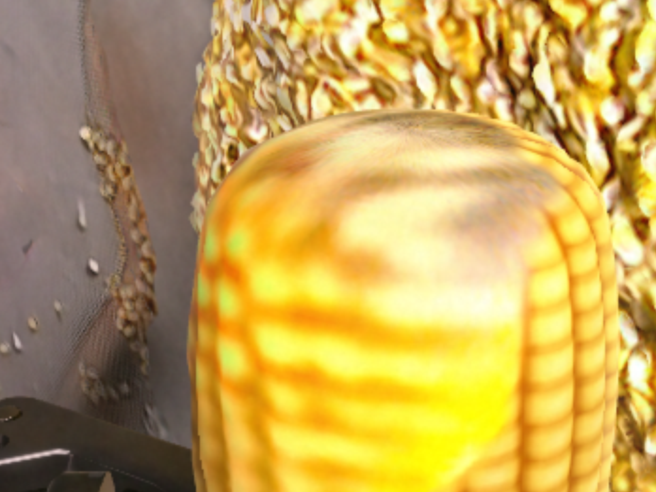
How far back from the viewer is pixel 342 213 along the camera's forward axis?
142mm

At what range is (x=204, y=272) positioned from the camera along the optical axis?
0.506 feet

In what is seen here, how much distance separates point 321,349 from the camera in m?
0.142

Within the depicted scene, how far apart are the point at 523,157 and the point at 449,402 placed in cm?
3.2

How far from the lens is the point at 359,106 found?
0.418m

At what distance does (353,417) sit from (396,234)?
0.070ft

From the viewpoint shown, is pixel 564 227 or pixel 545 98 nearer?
pixel 564 227

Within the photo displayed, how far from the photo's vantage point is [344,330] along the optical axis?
5.51 inches

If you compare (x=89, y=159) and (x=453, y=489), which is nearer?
(x=453, y=489)

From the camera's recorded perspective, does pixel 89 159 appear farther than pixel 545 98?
Yes

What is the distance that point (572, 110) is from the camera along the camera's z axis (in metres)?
0.343

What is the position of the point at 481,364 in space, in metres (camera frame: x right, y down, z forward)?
(0.017, 0.013, 0.140)

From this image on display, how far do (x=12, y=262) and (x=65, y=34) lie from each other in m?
0.193

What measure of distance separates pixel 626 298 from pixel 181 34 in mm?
319

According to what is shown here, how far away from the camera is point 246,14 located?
474mm

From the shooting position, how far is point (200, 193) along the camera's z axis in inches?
21.55

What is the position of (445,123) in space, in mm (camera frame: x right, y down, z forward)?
(15, -15, 159)

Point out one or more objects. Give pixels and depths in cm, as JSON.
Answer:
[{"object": "yellow corn ear", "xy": [370, 274], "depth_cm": 13.9}]
